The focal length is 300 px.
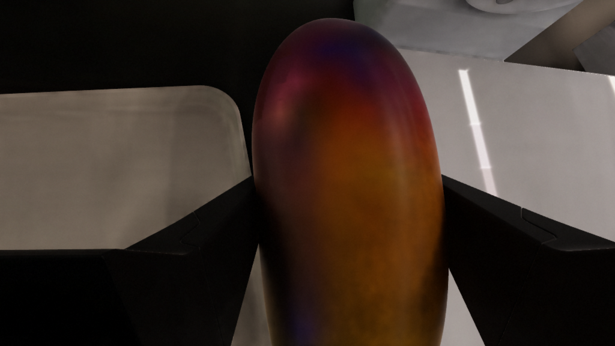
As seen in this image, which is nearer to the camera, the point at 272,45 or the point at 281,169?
the point at 281,169

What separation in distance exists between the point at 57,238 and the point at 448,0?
14.70 inches

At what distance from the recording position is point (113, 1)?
28.1cm

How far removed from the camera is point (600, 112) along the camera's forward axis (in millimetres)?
253

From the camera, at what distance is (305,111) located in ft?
0.28

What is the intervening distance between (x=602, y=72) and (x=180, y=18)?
500 millimetres

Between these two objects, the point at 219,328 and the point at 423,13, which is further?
the point at 423,13

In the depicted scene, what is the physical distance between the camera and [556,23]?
0.44 metres

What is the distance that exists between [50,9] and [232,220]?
1.046 feet

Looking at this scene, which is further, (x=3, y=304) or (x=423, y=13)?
(x=423, y=13)

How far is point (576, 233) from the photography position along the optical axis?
6.3cm

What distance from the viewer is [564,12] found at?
29.9cm

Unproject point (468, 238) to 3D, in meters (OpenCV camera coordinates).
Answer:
(0.044, 0.018, 0.082)

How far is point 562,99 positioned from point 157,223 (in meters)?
0.34

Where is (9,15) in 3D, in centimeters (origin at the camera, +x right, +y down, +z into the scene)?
(-25.1, -13.3, 25.5)

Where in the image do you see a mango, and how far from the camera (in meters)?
(327,200), 0.080 meters

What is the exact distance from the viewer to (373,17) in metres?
0.30

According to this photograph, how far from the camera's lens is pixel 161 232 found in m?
0.07
